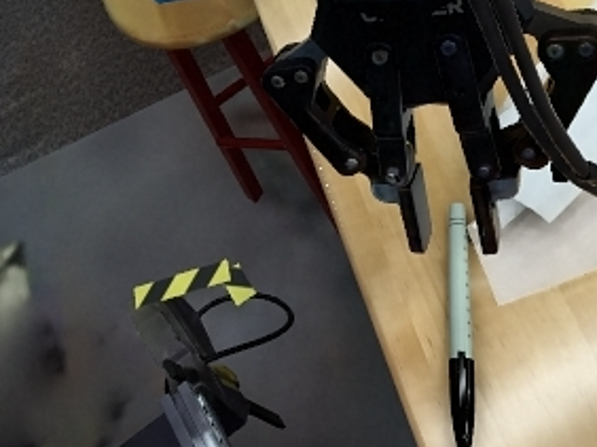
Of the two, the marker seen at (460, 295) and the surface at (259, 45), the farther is the surface at (259, 45).
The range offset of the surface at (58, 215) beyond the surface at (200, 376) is 1.15 m.
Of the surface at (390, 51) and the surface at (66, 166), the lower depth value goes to the surface at (390, 51).
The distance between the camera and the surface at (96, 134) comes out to 1.82 m.
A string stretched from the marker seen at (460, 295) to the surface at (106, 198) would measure 1.39 m.
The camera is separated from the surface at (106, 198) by 1.75 m.
